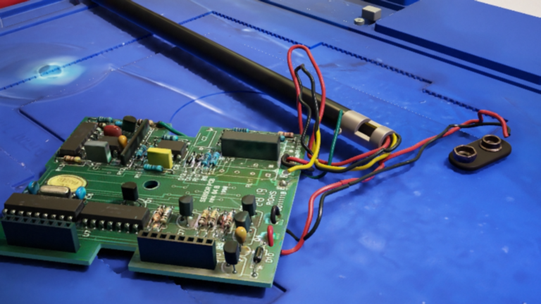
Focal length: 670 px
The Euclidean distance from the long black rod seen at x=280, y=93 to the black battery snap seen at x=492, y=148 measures 77 mm.
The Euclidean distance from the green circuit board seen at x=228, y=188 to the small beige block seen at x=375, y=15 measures 158 mm.
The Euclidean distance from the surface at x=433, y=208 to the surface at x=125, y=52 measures 168 mm.
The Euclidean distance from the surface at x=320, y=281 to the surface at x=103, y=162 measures 87 mm.
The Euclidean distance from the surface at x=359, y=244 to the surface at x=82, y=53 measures 174 mm.
